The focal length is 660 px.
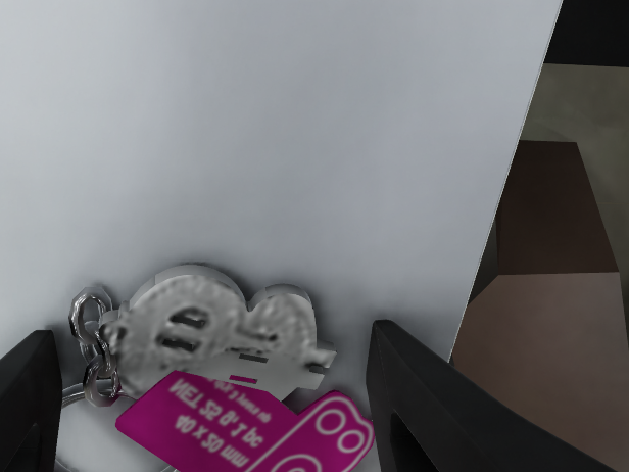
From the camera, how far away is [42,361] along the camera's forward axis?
3.77 inches

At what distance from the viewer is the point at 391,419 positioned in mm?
103

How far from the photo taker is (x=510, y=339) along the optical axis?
3.289 feet

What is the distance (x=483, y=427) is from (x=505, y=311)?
930 mm

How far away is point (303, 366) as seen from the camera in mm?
113

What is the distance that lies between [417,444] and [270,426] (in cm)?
2.8

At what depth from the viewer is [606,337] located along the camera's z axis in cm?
102.6

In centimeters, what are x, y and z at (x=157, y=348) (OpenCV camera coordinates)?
(-2.6, 1.8, 10.4)

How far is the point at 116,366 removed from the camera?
104 mm

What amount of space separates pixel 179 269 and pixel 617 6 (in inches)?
39.55

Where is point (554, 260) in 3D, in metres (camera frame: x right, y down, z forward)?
(0.327, 0.031, 0.974)

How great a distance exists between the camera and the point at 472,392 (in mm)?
85

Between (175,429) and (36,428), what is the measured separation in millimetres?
26

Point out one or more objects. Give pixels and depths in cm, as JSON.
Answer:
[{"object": "silver keychain", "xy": [194, 327], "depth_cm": 10.3}]

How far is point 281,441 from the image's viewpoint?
0.12m

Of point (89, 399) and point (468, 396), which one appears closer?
point (468, 396)
